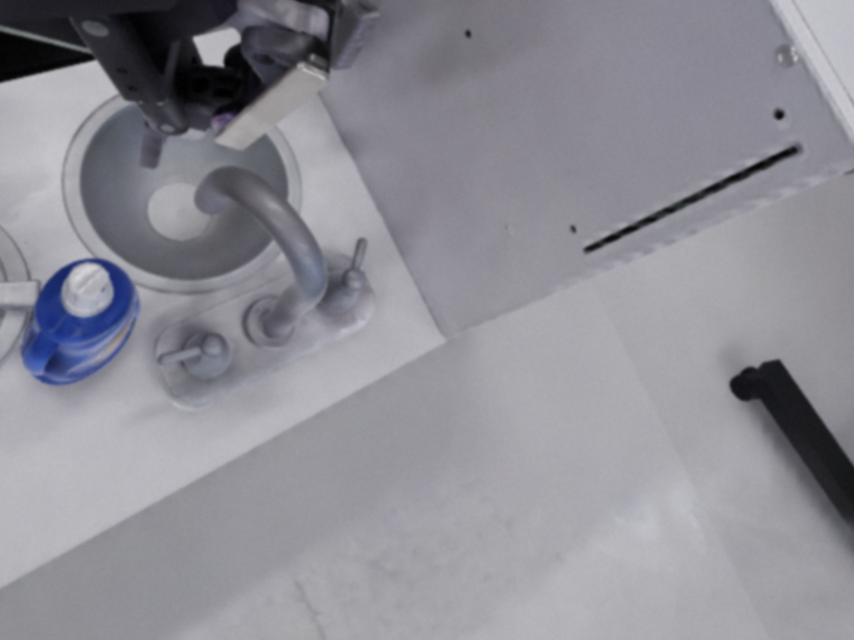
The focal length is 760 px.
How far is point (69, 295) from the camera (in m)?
0.388
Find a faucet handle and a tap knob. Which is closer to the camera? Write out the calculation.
Faucet handle: pixel (204, 346), depth: about 45.8 cm
Tap knob: pixel (349, 280), depth: about 51.0 cm
Depths: 45.8 < 51.0
Answer: faucet handle
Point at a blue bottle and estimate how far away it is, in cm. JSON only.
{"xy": [65, 347], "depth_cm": 41.2}
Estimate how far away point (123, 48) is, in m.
0.188
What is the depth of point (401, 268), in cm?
60.3
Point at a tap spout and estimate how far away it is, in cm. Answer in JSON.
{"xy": [268, 199], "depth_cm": 40.2}
